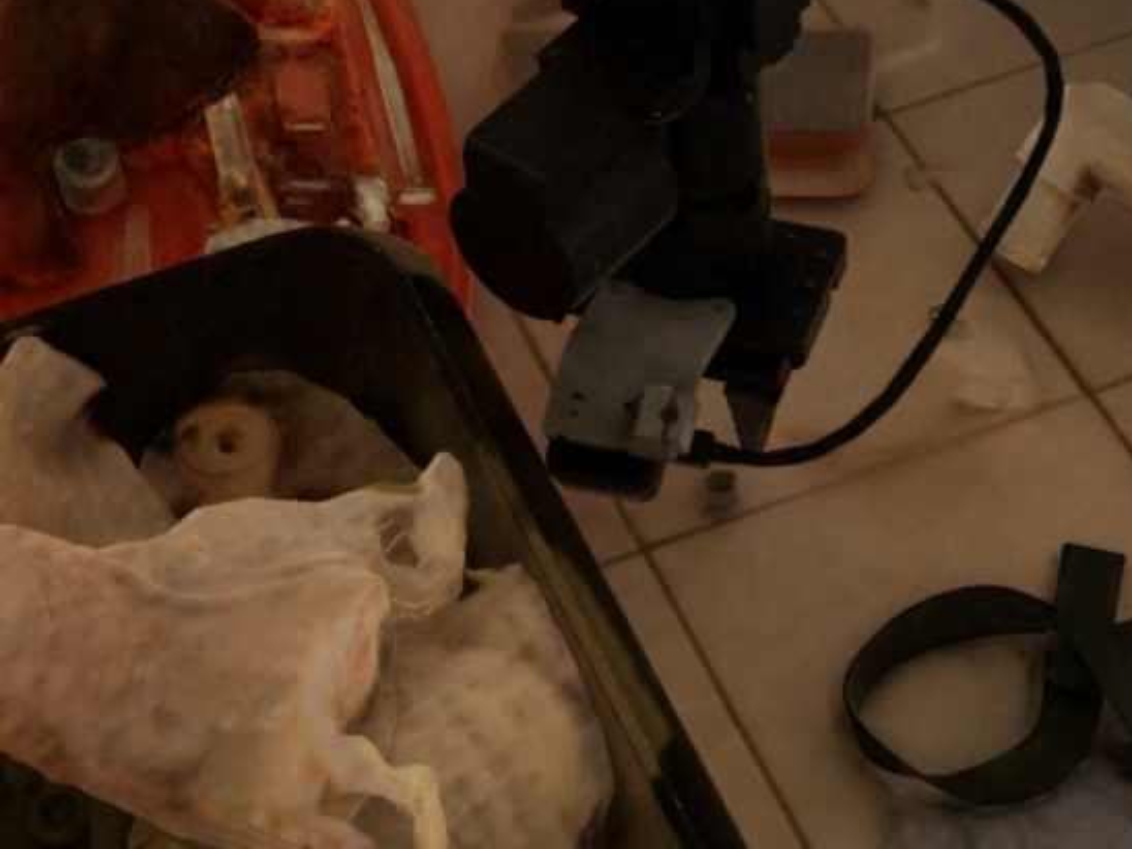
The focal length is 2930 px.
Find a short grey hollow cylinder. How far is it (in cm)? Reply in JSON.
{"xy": [98, 164], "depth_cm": 136.2}
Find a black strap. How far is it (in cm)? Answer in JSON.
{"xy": [1075, 622], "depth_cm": 112.4}
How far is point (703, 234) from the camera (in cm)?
106.7
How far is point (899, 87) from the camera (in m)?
1.381
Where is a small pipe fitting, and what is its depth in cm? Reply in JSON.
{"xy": [360, 199], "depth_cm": 129.9}
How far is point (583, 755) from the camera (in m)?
0.903
